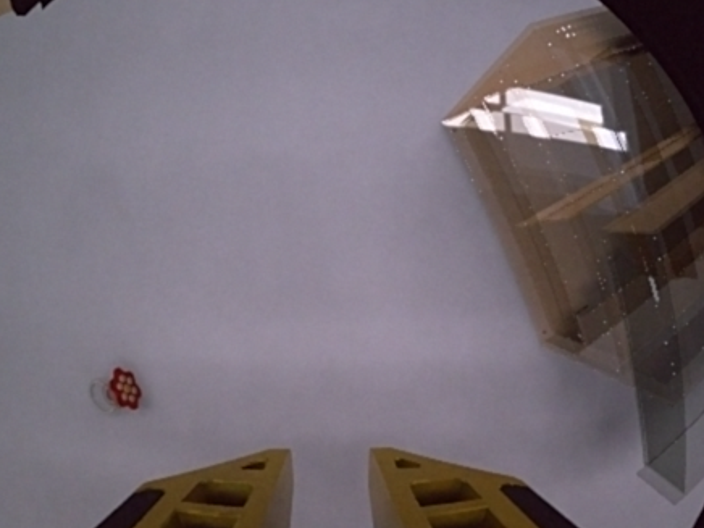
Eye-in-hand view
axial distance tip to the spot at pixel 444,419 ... 93 millimeters
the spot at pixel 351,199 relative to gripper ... Right: 13 millimeters, up: 46 millimeters and forward: 123 millimeters
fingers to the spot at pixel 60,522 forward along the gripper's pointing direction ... 68 millimeters
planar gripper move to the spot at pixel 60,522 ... Left: 196 millimeters and down: 162 millimeters
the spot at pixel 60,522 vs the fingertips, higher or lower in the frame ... Lower
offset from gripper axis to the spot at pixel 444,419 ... Right: 63 millimeters and down: 65 millimeters
